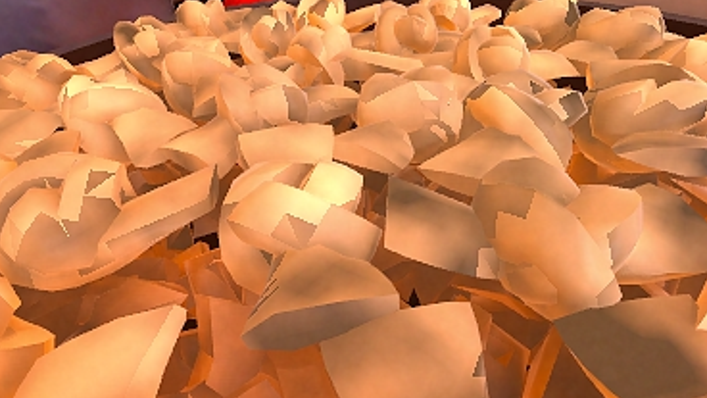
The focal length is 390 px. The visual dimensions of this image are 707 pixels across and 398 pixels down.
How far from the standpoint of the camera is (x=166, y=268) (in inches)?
3.48

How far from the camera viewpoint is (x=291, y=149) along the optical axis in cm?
8.5

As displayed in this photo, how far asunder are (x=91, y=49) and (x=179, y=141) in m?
0.146

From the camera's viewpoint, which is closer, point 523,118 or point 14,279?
point 14,279

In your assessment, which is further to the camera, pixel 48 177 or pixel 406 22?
pixel 406 22

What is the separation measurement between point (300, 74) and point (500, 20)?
0.171 metres

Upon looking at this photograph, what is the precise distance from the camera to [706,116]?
97mm

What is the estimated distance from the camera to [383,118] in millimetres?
101

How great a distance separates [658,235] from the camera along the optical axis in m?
0.070

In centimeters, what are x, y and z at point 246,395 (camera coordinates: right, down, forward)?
(-1.8, 3.3, 6.2)

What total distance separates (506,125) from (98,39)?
210mm

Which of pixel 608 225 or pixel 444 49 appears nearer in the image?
pixel 608 225

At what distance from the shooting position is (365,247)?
0.222 feet

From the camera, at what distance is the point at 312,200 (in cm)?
6.1

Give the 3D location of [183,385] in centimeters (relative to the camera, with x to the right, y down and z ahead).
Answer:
(-3.5, 3.8, 7.4)

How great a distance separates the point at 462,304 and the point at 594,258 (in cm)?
1.9

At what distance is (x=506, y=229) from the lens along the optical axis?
6.5cm
